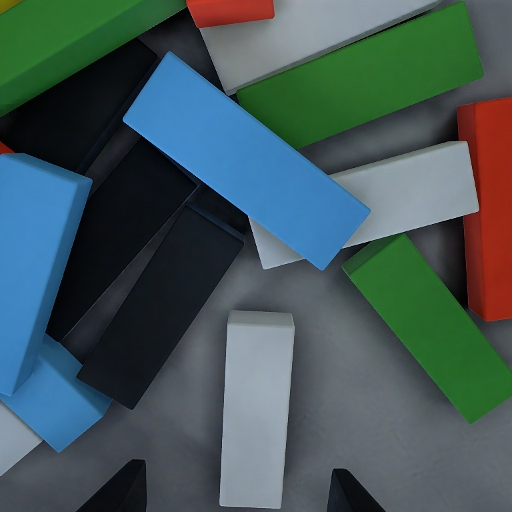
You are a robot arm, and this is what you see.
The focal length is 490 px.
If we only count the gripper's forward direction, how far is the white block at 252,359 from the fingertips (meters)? 0.023 m.
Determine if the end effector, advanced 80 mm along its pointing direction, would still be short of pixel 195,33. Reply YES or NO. NO.
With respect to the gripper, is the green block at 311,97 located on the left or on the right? Right.
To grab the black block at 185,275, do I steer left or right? Left.
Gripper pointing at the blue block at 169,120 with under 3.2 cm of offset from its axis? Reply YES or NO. NO.
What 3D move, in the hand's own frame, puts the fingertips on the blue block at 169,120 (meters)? 0.013 m left, 0.073 m up, 0.019 m forward.
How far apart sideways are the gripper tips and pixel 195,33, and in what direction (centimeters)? 1.0 cm left.
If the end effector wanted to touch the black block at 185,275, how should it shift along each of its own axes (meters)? 0.013 m left, 0.038 m up, 0.025 m forward.
